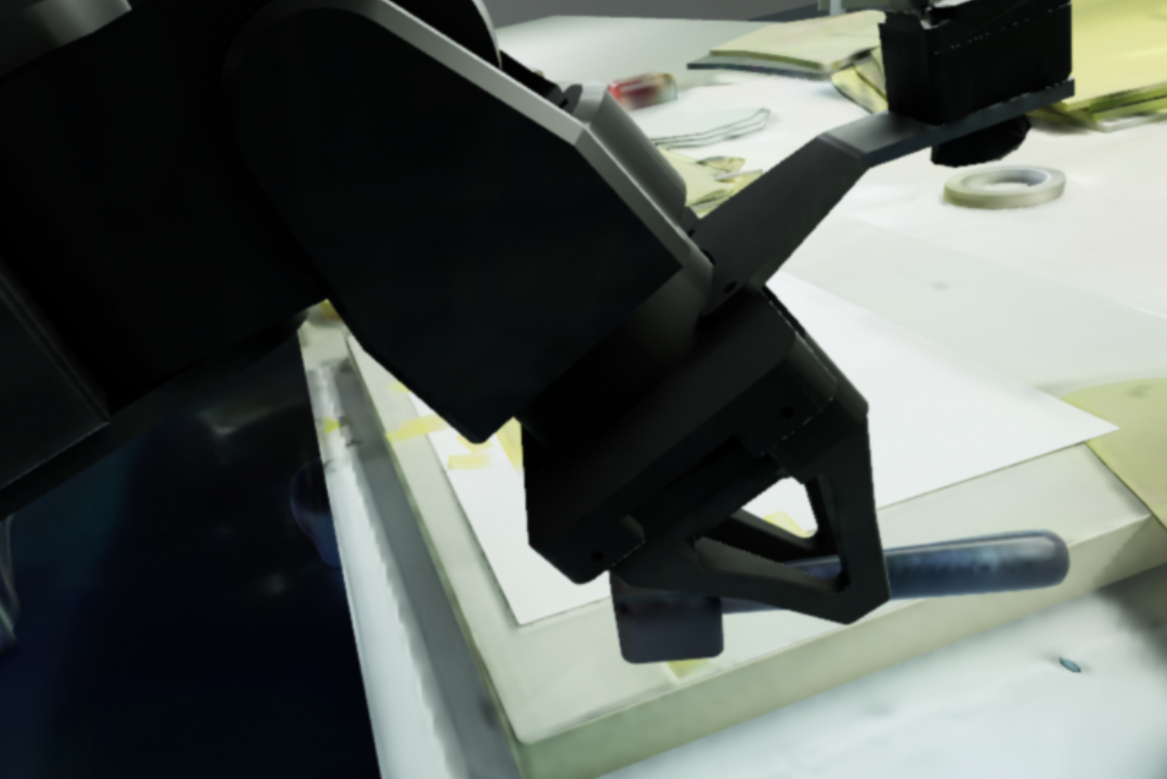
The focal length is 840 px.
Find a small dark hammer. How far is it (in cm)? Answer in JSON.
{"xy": [968, 557], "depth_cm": 22.3}
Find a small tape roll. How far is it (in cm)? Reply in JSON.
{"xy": [959, 197], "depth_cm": 69.5}
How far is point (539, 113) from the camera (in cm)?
13.9
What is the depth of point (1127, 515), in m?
0.310
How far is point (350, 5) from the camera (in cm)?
13.1
